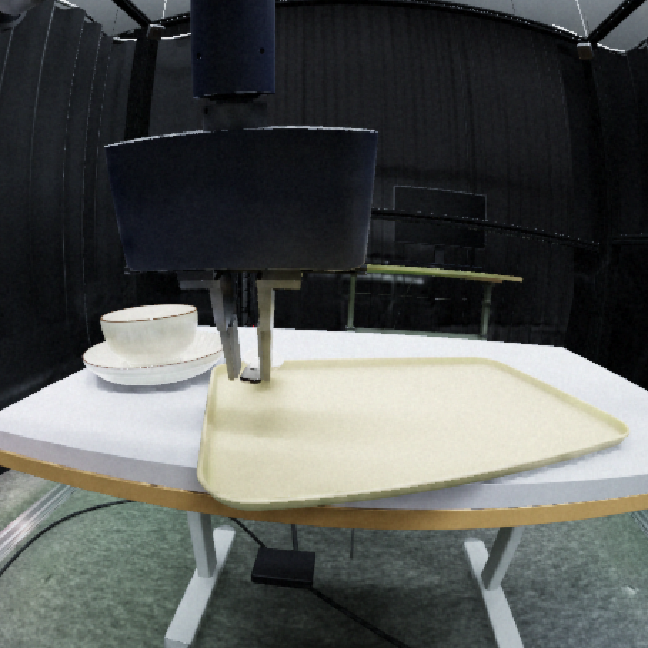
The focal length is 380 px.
The white bowl located at (174, 330) has a depth from the camera of 374 millimeters.
The real-world distance between pixel (40, 387) and the white bowl located at (174, 330) is approximately 1299 millimeters.
In the real scene, pixel (447, 196) and the beige tray located at (300, 437) are separated by 1972 millimeters, point to point.
